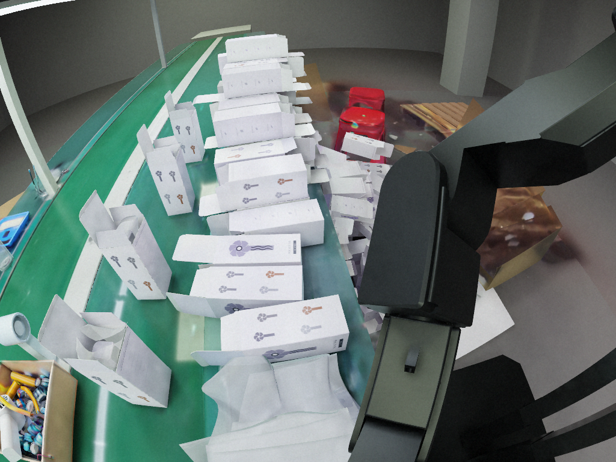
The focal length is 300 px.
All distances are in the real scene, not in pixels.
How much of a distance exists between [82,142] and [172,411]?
56.44 inches

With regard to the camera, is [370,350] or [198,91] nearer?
[370,350]

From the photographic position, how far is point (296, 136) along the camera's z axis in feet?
2.385

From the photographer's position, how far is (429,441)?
0.696ft

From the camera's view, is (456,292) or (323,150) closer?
(456,292)

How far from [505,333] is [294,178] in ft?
4.288

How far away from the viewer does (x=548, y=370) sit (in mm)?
1023

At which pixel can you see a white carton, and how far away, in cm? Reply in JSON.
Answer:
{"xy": [313, 328], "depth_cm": 43.8}

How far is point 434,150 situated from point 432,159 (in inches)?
1.51

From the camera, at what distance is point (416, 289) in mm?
232

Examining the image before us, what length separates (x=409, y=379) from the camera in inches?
9.43

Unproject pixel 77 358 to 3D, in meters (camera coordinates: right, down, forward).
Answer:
(-0.310, 0.171, 0.299)

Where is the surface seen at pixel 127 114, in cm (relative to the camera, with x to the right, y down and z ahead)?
(-101.7, -65.7, 141.3)

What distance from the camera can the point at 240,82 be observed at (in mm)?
742

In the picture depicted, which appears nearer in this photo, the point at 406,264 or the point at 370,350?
the point at 406,264

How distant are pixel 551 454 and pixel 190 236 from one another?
34.60 inches

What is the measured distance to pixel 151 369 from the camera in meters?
0.385

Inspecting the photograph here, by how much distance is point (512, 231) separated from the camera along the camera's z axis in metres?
1.294
